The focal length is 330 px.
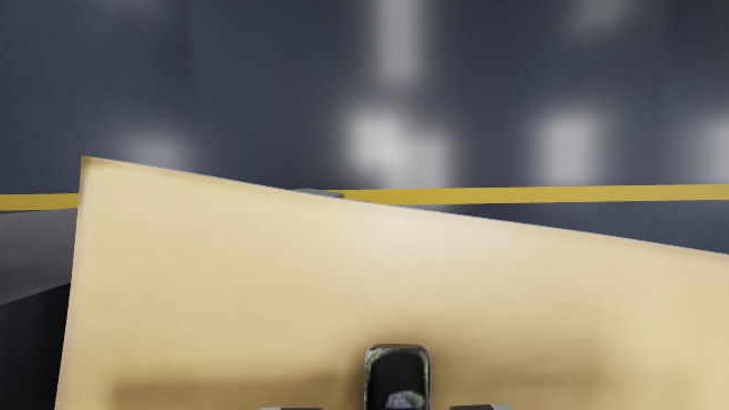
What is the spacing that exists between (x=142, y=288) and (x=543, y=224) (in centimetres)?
137.2

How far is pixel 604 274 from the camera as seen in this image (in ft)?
0.360

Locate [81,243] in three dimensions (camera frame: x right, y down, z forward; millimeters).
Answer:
(-95, 13, 118)

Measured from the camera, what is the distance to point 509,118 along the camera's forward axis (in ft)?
4.005

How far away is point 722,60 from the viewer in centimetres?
114.3

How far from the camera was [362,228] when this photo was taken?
4.46 inches

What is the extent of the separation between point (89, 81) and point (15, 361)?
1.585 m

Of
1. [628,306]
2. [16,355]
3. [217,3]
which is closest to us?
[628,306]

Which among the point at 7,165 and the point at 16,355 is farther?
the point at 7,165

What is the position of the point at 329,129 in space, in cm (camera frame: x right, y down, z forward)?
(-12.8, -29.2, 127.6)

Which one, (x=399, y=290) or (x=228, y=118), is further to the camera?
(x=228, y=118)

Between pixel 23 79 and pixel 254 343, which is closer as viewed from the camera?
pixel 254 343

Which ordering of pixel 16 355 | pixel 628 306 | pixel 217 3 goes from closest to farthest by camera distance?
pixel 628 306 < pixel 16 355 < pixel 217 3

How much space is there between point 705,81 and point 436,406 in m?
1.755

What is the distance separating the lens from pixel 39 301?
5.80 inches

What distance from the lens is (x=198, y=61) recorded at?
4.250ft

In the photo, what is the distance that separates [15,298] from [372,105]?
1208 mm

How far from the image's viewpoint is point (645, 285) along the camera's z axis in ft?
0.359

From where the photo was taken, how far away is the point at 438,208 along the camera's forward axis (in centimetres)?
126.6

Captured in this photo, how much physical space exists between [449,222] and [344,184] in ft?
3.882

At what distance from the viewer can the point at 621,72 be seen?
1176mm

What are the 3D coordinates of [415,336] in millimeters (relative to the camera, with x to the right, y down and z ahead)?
(19, 47, 115)
